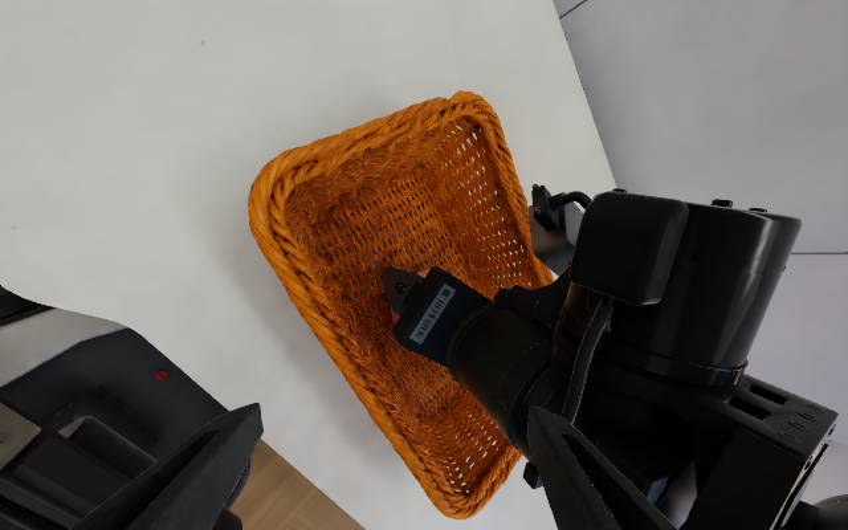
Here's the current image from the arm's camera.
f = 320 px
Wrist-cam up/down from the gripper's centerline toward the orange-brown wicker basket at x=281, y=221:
up
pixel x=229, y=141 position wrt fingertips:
left 13.1cm, then up 8.6cm, then forward 17.8cm
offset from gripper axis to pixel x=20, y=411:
left 26.4cm, then down 9.2cm
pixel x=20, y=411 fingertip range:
30.4cm
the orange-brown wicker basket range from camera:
17.0cm
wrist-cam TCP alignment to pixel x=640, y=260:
right 6.7cm, then up 3.7cm
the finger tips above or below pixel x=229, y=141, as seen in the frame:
below
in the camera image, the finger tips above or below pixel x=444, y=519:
above
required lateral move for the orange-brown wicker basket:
left
